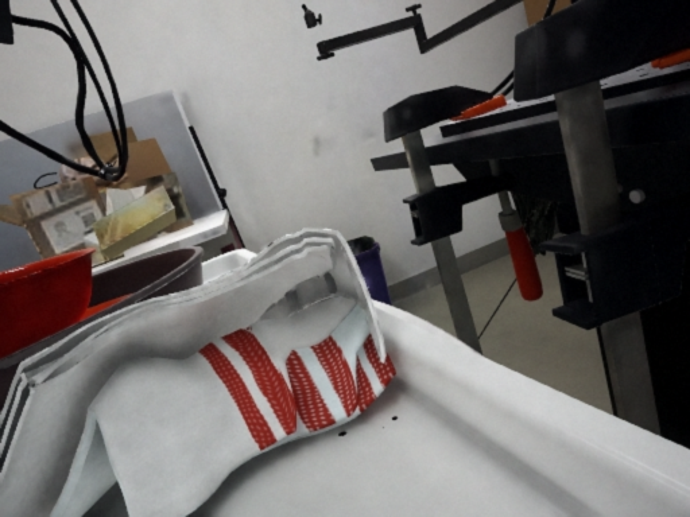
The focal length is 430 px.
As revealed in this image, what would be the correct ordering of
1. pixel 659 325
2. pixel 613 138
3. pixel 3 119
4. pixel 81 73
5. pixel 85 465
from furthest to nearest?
pixel 3 119 > pixel 81 73 > pixel 659 325 > pixel 613 138 > pixel 85 465

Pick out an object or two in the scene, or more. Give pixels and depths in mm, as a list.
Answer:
- white towel (185, 426): 156 mm

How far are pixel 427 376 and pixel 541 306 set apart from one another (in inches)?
66.73

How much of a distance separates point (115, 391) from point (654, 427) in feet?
0.778

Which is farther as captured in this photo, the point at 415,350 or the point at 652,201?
the point at 652,201

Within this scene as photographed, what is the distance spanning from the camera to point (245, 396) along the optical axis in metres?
0.172

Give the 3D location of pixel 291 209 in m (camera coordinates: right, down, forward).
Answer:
(-0.248, -0.229, 2.006)

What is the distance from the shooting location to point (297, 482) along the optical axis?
147 mm

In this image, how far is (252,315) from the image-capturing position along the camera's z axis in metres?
0.236

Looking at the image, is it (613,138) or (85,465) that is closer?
(85,465)

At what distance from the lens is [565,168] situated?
13.15 inches

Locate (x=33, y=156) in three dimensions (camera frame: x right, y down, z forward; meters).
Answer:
(-1.237, -0.403, 1.709)

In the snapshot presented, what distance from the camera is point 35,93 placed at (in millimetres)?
1687

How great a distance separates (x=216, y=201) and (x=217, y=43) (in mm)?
659

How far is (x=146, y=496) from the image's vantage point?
135mm

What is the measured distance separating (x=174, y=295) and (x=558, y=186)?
1.013 feet

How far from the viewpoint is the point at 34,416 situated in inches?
5.40

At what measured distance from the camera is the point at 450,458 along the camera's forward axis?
0.441 ft
